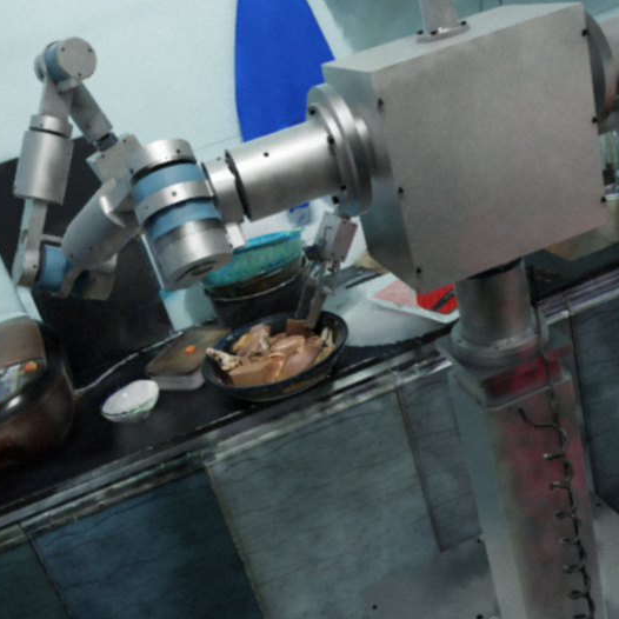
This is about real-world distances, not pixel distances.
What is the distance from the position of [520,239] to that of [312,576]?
954mm

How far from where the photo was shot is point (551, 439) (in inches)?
43.63

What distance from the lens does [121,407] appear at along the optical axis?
151.9 cm

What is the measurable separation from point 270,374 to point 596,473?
0.83m

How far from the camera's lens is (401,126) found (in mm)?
858

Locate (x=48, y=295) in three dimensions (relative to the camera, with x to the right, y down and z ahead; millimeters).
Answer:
(-581, -30, 1698)

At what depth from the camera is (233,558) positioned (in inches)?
60.35

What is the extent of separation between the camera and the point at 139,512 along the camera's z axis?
1436 millimetres

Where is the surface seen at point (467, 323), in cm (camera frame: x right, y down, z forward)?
(22.2, 1.9, 106.8)

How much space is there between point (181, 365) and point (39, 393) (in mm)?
281

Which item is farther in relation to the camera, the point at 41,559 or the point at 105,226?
the point at 41,559

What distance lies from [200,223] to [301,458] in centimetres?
75.3

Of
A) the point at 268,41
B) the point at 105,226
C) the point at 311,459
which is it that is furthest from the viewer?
the point at 268,41

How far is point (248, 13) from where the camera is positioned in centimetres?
160.1

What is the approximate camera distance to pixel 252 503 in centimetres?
150.2

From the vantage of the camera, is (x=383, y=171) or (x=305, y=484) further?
(x=305, y=484)

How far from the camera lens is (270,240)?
1.55 m
